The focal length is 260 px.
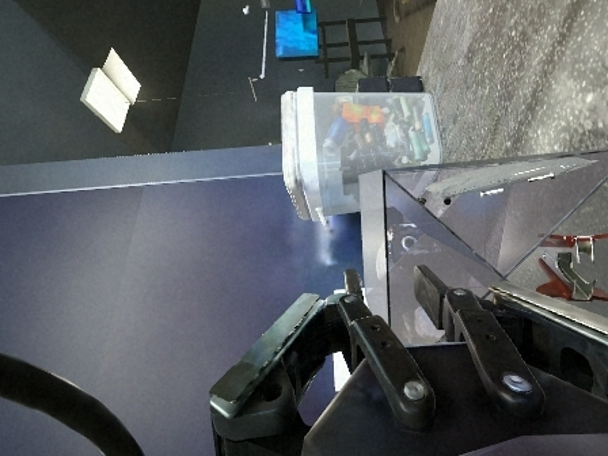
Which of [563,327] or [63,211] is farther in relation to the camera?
[63,211]

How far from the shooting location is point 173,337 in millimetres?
639

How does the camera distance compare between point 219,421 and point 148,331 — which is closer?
point 219,421

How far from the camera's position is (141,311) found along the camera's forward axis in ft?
2.214

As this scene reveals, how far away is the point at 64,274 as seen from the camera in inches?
29.32

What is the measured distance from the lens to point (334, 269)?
642 millimetres

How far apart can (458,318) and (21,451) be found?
2.941 feet

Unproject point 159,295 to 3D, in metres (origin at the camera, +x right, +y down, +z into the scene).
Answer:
(-0.336, 0.164, 0.684)

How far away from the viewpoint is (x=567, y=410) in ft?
0.191

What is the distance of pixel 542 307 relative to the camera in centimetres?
9.0

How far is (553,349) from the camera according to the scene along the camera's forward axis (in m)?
0.088

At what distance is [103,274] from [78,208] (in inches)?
9.32

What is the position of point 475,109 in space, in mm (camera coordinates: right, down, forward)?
(214, -144, 301)

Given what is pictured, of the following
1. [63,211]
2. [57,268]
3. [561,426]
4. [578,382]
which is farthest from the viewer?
[63,211]

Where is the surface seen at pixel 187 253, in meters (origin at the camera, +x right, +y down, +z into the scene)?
(-0.283, 0.066, 0.718)

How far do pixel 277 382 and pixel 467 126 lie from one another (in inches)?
14.75

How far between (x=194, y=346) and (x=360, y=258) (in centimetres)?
42.8

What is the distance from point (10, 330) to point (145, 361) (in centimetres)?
35.3

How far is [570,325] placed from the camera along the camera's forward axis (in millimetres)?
82

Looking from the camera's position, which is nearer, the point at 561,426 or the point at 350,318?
the point at 561,426

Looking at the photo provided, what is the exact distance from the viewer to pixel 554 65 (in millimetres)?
188

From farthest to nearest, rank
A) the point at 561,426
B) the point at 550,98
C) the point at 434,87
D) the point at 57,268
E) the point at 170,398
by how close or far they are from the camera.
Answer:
the point at 57,268, the point at 170,398, the point at 434,87, the point at 550,98, the point at 561,426

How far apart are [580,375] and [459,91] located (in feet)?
1.198
